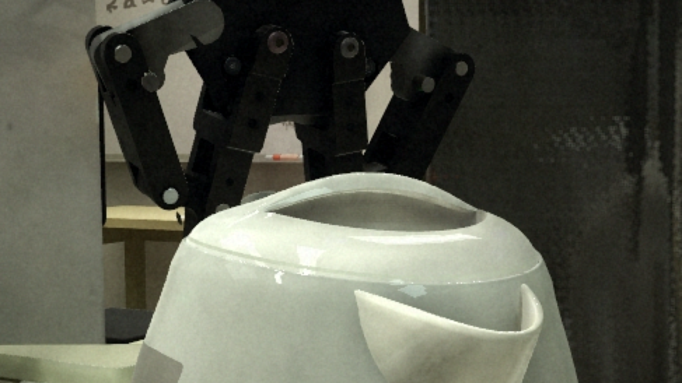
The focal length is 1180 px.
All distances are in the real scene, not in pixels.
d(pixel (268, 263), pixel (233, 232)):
0.019 metres
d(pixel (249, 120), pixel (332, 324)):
0.106 metres
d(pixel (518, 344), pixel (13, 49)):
1.420 metres
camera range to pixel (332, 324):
0.292 metres
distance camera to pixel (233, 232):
0.317 metres
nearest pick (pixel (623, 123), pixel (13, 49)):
pixel (623, 123)
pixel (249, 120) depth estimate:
0.378 metres
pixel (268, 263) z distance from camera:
0.303 metres
